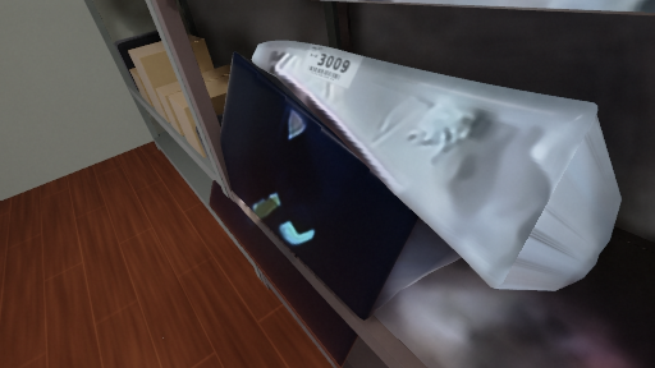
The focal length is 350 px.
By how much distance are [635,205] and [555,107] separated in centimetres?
62.0

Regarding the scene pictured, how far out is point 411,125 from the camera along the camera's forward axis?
32.0 cm

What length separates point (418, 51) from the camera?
0.907 meters

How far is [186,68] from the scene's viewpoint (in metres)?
0.779

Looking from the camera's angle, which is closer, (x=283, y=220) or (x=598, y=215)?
(x=598, y=215)

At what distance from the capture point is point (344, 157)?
454mm

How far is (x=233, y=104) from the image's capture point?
2.347 feet

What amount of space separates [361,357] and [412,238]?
0.615 metres

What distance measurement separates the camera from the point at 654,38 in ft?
1.758

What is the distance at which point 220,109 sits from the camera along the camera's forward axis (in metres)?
1.121

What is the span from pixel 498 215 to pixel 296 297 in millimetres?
666

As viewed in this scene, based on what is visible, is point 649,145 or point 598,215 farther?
point 649,145

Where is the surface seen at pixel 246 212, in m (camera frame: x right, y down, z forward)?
(-0.220, 0.078, 0.938)

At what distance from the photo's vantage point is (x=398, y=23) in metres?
0.918

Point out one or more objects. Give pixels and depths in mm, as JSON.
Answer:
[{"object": "white bag", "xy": [532, 202], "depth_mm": 256}]

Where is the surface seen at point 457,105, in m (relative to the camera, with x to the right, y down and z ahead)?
(0.106, -0.064, 0.284)

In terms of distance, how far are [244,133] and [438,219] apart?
50.6 cm

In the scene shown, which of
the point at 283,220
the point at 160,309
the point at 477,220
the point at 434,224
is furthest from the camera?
the point at 160,309
